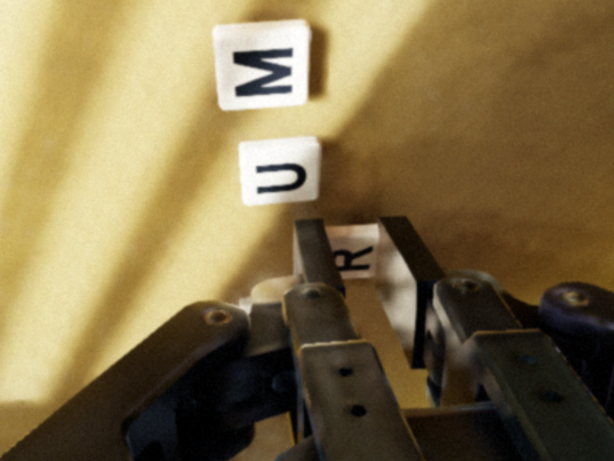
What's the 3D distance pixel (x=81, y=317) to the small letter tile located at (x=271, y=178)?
0.081 m
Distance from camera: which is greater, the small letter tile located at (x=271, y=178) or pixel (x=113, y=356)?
pixel (x=113, y=356)
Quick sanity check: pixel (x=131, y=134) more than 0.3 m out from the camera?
nope
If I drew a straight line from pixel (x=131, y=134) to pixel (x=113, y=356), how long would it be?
0.097 m
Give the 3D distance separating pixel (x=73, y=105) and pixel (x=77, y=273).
0.059 m
